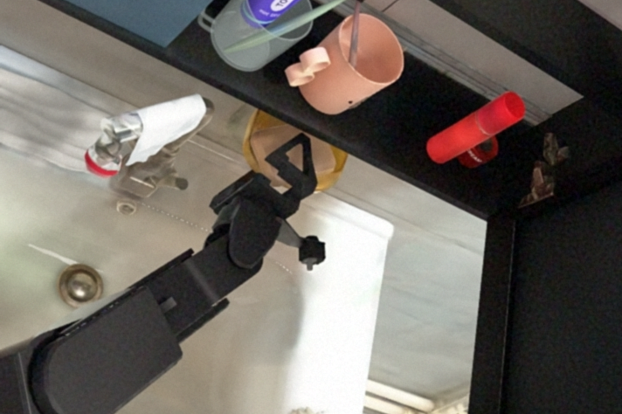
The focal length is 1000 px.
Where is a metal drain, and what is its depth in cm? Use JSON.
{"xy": [84, 283], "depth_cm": 136.4}
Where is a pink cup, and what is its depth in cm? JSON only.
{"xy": [313, 75], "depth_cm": 108.4}
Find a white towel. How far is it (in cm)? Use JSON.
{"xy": [165, 124], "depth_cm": 110.3}
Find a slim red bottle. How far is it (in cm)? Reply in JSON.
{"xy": [442, 151], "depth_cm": 120.7}
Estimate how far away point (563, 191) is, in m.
1.146
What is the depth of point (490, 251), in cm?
121.3
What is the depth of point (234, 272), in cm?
111.9
